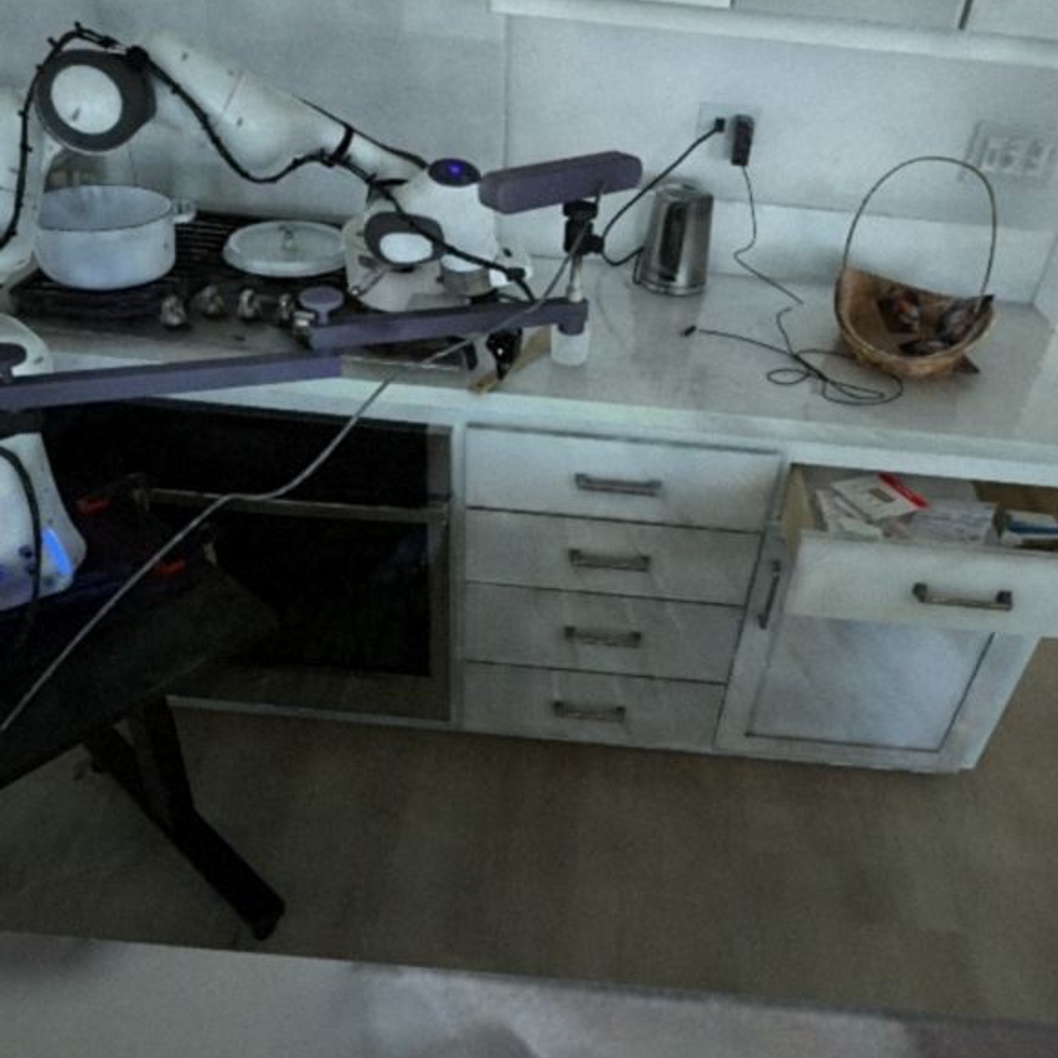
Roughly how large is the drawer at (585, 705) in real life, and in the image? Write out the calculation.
Real size: about 52.8 cm
Edges: (464, 694), (717, 717)
Apparent size = sqrt((717 - 464)^2 + (717 - 694)^2) = 254 px
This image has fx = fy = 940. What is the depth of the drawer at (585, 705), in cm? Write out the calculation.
Depth = focal length * real size / apparent size = 940 * 52.8 / 254 = 195.4 cm
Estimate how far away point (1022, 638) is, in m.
1.790
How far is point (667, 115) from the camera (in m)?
1.855
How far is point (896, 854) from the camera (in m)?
1.990
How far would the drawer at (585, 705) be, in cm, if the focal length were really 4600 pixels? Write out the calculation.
Depth = focal length * real size / apparent size = 4600 * 52.8 / 254 = 956.2 cm
